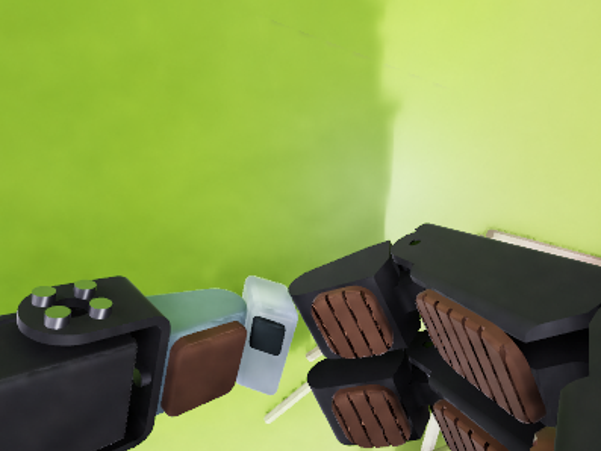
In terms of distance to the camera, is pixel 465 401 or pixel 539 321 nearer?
pixel 539 321

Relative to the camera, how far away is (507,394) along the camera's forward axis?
64 millimetres

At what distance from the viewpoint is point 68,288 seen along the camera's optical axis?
0.244 ft

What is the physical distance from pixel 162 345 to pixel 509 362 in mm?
58

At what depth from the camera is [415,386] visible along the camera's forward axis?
10.1 centimetres

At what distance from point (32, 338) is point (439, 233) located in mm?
79

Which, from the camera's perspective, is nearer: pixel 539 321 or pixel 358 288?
pixel 539 321

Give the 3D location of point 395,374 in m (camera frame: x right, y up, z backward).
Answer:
(0.022, -0.034, -0.097)

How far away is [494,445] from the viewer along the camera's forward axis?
7.3cm

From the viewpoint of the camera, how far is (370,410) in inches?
3.86

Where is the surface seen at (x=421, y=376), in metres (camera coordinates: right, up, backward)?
(0.029, -0.036, -0.102)

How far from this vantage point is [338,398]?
99 millimetres

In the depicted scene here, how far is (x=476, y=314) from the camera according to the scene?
65mm

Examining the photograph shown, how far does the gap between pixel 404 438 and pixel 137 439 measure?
0.201 feet

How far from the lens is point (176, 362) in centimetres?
7.9

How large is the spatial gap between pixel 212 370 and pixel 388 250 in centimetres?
4.7

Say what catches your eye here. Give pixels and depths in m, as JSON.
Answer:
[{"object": "small pale rounded box", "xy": [268, 303], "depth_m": 0.094}, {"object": "loose stick", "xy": [277, 412], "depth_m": 0.164}]
